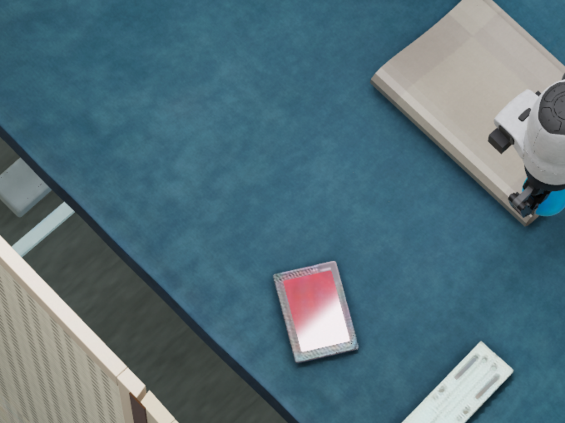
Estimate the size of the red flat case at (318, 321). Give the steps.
Physical size: about 13.1 cm
Edge pixels: (304, 267), (327, 356)
Apparent size = sqrt((327 - 304)^2 + (356 - 267)^2) = 92 px
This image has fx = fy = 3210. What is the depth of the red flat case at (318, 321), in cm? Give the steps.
Distance = focal length * physical size / apparent size = 3210 * 13.1 / 92 = 457.1 cm
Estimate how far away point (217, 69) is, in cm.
447.3
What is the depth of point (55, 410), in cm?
385.5
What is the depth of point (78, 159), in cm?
442.4
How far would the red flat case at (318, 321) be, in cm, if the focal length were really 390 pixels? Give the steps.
Distance = focal length * physical size / apparent size = 390 * 13.1 / 92 = 55.5 cm
